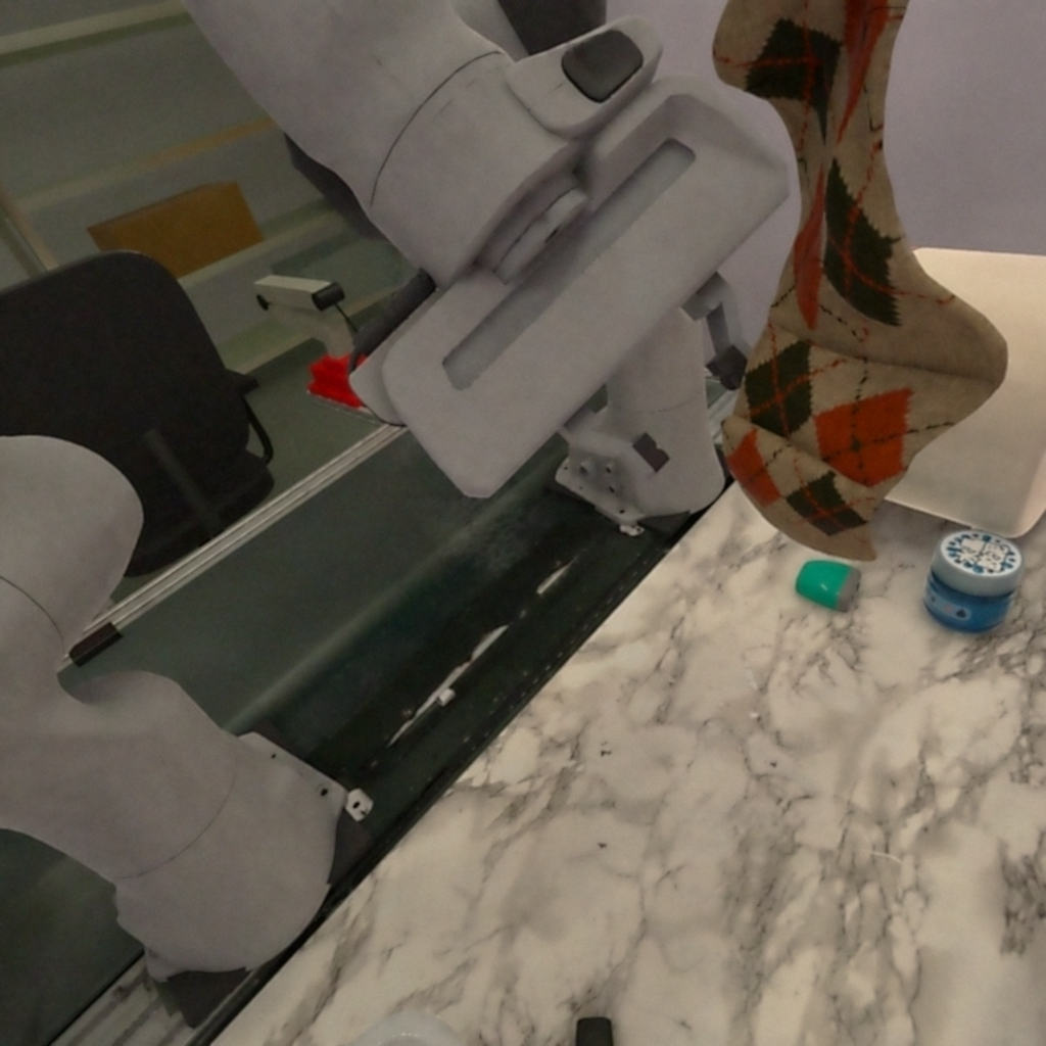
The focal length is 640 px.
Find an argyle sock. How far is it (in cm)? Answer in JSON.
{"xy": [857, 285], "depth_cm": 19.9}
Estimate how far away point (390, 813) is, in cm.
56.4
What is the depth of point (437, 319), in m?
0.27
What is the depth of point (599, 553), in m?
0.76
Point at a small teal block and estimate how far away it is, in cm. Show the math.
Pixel: (821, 577)
Endpoints: (799, 572), (841, 587)
Size in the image = √((841 - 799)² + (587 - 572)²) = 45 px
True size ≈ 4.2 cm
Depth = focal length × true size / size in the image = 640 × 4.2 / 45 = 59.7 cm
